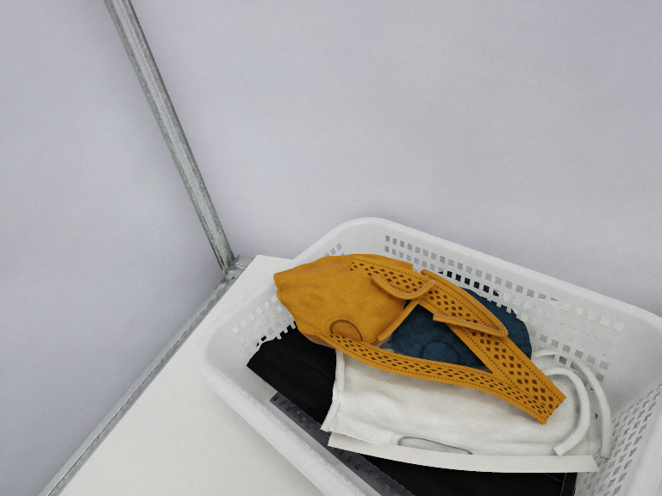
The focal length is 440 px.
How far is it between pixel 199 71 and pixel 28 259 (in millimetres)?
275

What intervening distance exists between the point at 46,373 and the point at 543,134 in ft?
1.822

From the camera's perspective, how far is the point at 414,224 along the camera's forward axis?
1.728 ft

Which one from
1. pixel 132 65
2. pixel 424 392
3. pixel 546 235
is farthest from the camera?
pixel 132 65

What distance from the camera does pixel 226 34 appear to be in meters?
0.471

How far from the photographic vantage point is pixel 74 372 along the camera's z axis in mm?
497

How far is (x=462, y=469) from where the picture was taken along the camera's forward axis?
0.320 m

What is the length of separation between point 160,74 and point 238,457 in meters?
0.448

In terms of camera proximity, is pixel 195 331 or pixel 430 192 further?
pixel 195 331

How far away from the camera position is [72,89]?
461mm

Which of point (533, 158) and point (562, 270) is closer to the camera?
point (533, 158)

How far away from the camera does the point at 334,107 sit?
47.2 centimetres

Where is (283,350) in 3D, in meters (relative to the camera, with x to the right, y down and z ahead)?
(-0.049, 0.106, 0.454)

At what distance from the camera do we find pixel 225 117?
54.2cm

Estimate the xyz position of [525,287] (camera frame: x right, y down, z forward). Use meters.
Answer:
(0.182, 0.037, 0.411)

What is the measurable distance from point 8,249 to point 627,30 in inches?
22.21

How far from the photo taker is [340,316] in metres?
0.402

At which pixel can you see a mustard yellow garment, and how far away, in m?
(351, 316), 0.400 m
